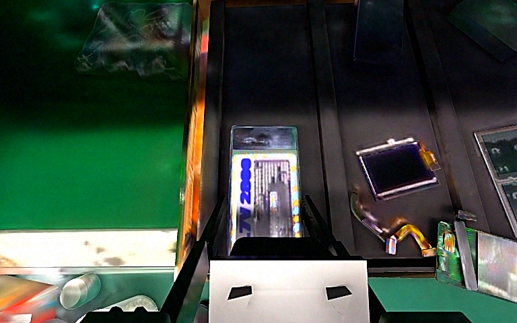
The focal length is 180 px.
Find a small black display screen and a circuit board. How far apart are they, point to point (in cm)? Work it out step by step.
Small black display screen: pixel (401, 166), depth ≈ 19.0 cm
Circuit board: pixel (463, 268), depth ≈ 15.7 cm
Offset in the image plane ≈ 9.4 cm
Depth offset = 19.0 - 15.7 = 3.3 cm
Distance = √(offset in the image plane² + depth offset²) = √(9.4² + 3.3²) = 10.0 cm
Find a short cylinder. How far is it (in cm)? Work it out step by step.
Pixel: (75, 290)
Opposite edges: (73, 279), (86, 302)
Span in the image = √((86 - 73)² + (302 - 279)²) = 26 px
Real span ≈ 3.2 cm
Distance from the camera = focal length · real span / span in the image = 180 · 3.2 / 26 = 22.2 cm
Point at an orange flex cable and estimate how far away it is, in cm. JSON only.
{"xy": [427, 251], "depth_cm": 16.8}
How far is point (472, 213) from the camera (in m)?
0.166
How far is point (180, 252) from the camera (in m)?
0.193
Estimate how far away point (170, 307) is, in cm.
6.5
